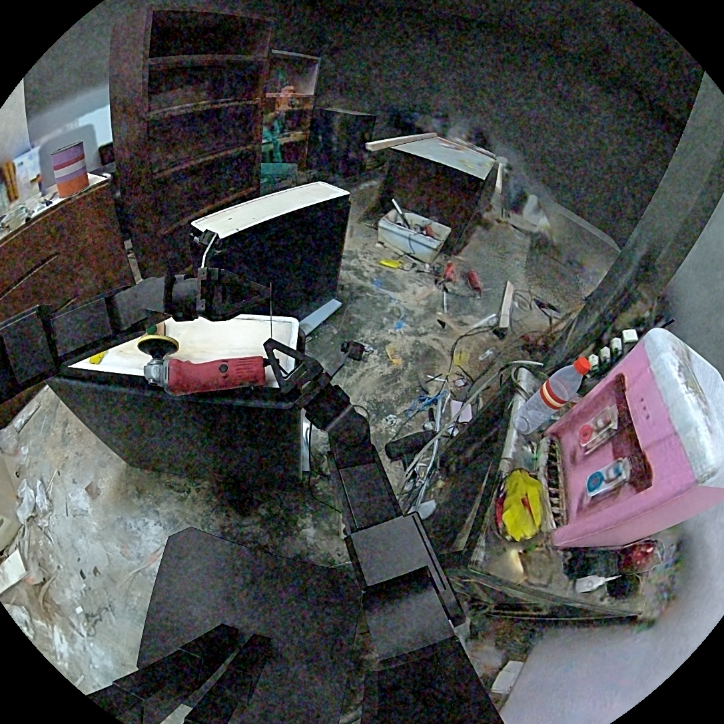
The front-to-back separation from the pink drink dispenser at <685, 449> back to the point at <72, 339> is 78 mm.
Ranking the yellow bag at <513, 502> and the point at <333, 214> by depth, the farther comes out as the point at <333, 214>.
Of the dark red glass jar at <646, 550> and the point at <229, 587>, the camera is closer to the dark red glass jar at <646, 550>.
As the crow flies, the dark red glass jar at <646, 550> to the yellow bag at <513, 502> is 376 mm.
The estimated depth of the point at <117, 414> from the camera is 646 mm.
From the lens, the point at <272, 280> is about 1258 mm away.
